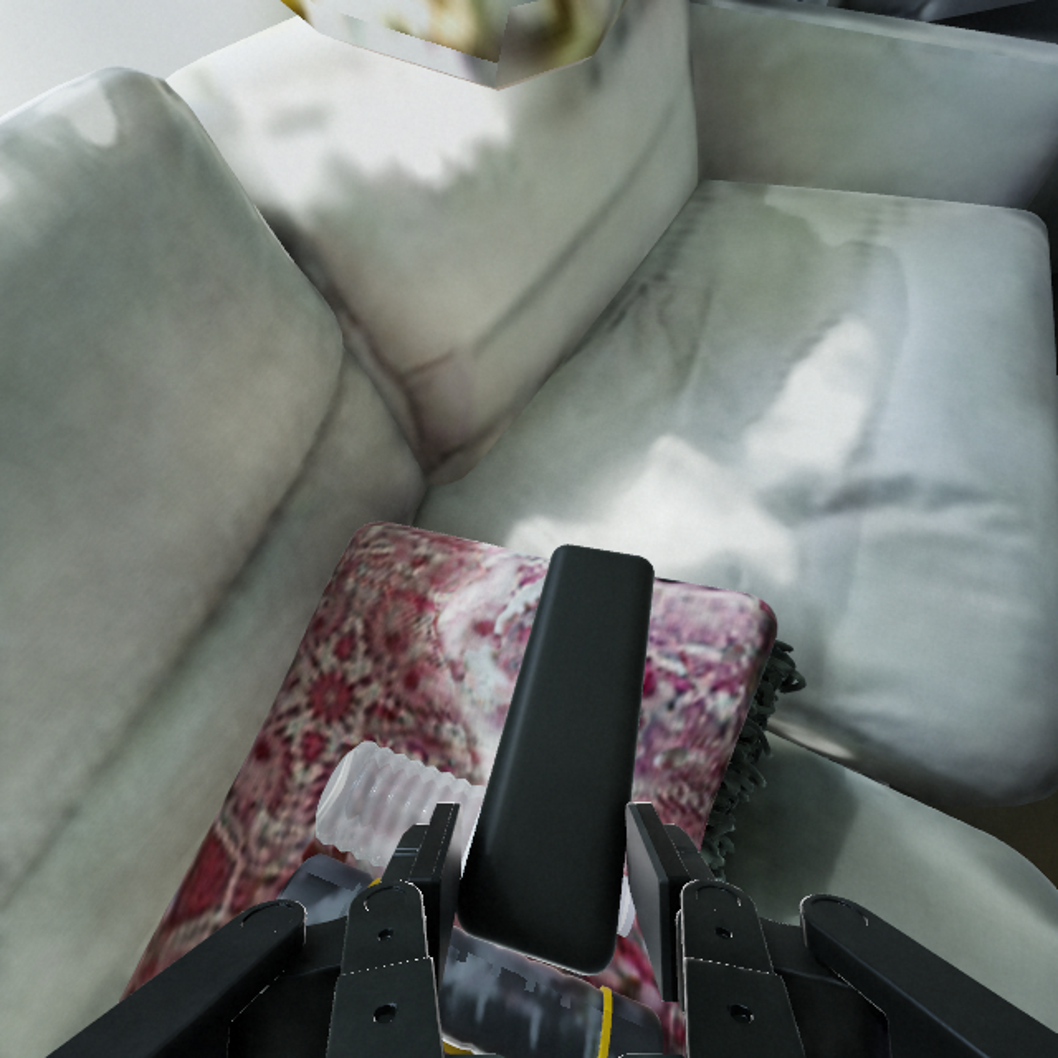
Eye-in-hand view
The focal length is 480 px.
Prompt: Tell me the distance from the viewpoint to the black rectangular block. Measure in millimeters. Number only.
Response: 146

Prompt: For the black rectangular block, is its width over 16 mm? Write 1 for yes and 0 for no.
Response: 1

